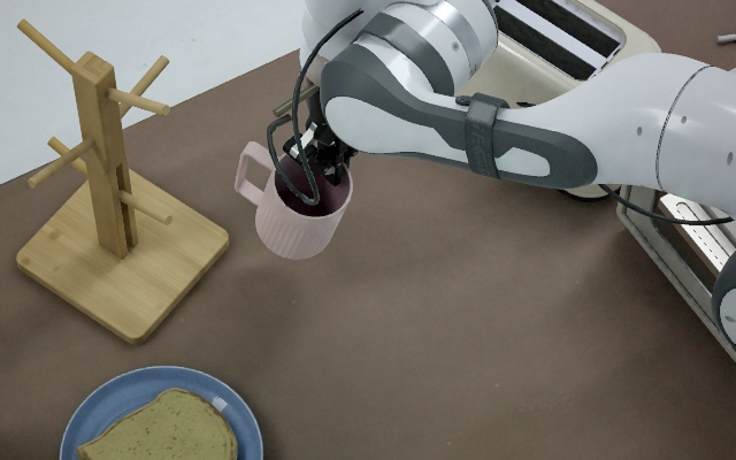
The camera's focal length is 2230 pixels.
is the camera less than 1 m away from the wooden mug rack seen at (115,224)
Format: JSON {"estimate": false}
Straight-line distance, the wooden mug rack seen at (115,224) to the spot at (307,53) in m? Format: JSON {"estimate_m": 0.34}
Estimate the real-world distance between the spot at (261,122) and the spot at (127,104). I need it in m. Format: JSON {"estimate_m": 0.38}
At what distance from the camera does the spot at (526,198) appear in m? Format: JSON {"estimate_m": 2.37}
what's the real distance the spot at (386,12) to the spot at (622,444)
I need it in m. Format: JSON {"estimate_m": 0.55}
please estimate depth for the spot at (261,122)
I need it in m. Format: JSON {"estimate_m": 2.41}
